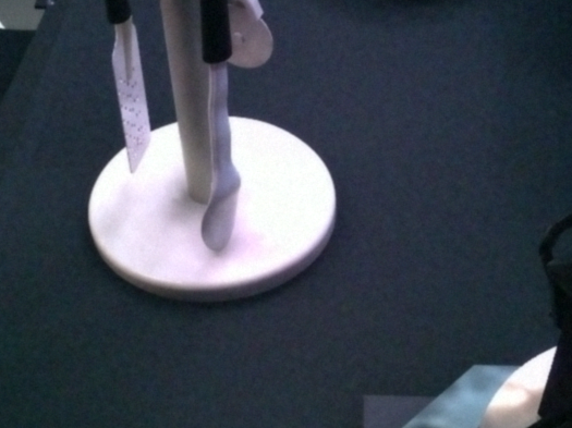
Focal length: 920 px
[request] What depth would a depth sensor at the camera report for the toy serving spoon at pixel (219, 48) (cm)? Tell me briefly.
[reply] Its depth is about 39.8 cm.
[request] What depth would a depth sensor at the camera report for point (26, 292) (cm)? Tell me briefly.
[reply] Its depth is about 47.8 cm.
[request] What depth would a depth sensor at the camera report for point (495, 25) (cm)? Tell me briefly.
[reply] Its depth is about 64.9 cm.
